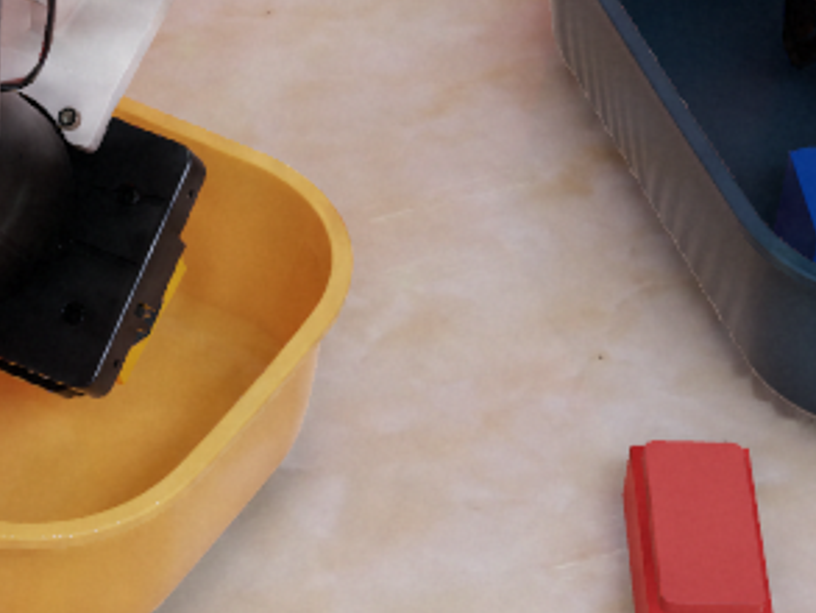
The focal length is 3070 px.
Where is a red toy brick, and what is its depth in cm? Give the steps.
Location: (700, 502)
Endpoints: (629, 565), (762, 551)
Span in the image = sqrt((762 - 629)^2 + (565 - 551)^2) = 134 px
Real span: about 3.6 cm
Distance = focal length * real span / span in the image = 3070 * 3.6 / 134 = 82.5 cm
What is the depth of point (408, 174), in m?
0.948
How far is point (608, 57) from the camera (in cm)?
92.1
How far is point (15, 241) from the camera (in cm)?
72.5
